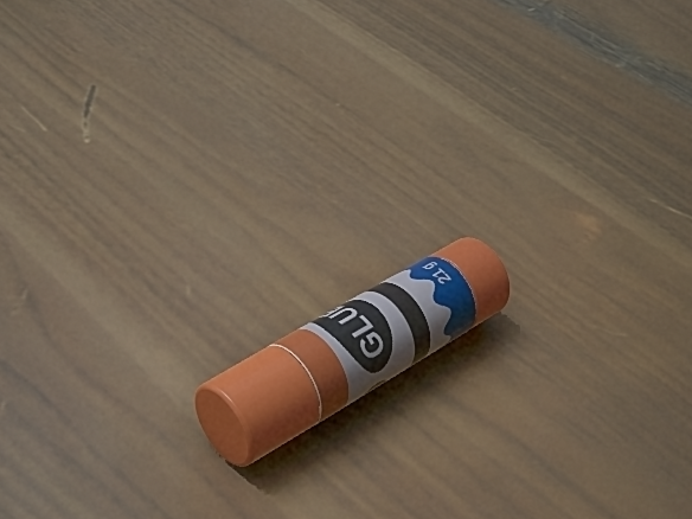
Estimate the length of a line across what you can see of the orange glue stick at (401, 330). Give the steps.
Physical span ~ 2.6 cm
Endpoints: (375, 285), (419, 361)
Span in pixels = sqrt((419 - 375)**2 + (361 - 285)**2) = 88 px
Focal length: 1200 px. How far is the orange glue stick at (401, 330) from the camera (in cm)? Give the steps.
Depth = focal length * physical span / span in pixels = 1200 * 2.6 / 88 = 35.5 cm
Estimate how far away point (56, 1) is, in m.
0.511
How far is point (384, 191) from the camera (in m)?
0.428
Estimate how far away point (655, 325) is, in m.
0.385
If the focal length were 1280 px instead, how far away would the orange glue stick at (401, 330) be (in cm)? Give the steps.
Depth = focal length * physical span / span in pixels = 1280 * 2.6 / 88 = 37.8 cm
